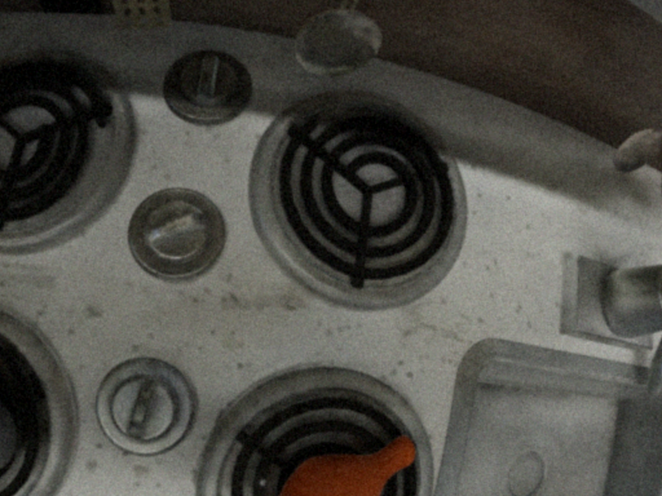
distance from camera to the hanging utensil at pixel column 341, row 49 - 22.7 centimeters
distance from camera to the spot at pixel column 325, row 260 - 25.3 centimeters
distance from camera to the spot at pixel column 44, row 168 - 23.4 centimeters
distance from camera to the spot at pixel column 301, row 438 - 23.9 centimeters
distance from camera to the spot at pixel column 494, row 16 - 25.8 centimeters
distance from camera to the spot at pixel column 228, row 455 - 22.6 centimeters
